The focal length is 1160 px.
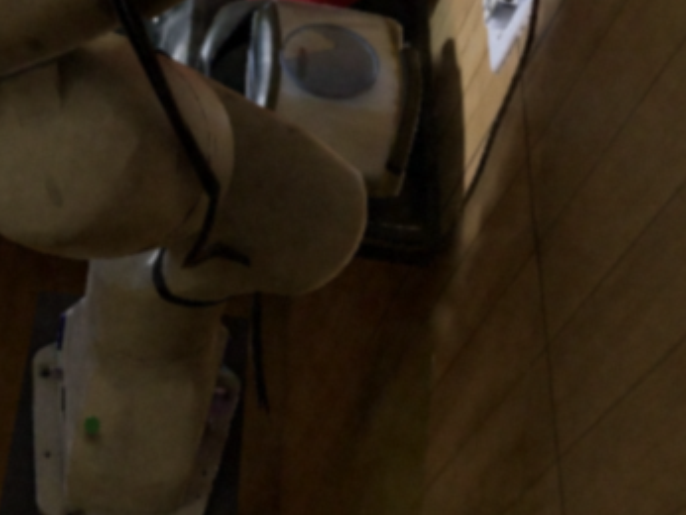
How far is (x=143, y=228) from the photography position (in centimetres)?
52.9

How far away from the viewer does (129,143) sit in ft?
1.59

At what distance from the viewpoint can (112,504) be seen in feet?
3.11

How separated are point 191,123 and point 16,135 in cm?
9.6

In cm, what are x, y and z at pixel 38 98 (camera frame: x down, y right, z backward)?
(-6.5, -12.5, -46.8)

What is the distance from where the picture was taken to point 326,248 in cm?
72.9

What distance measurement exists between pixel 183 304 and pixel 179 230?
0.737ft

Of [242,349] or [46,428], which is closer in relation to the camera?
[46,428]

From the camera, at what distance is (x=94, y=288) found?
86.7cm

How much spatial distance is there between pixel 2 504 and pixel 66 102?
0.57 m

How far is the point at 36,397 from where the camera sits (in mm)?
1001

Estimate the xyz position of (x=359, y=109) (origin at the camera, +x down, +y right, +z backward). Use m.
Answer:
(-0.149, 0.016, -1.167)

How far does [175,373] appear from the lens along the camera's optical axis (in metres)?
0.92

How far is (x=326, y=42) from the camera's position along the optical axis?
1.20 meters

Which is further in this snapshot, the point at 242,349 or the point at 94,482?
the point at 242,349

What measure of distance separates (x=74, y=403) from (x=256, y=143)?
32.4 centimetres

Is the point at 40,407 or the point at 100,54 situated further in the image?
the point at 40,407
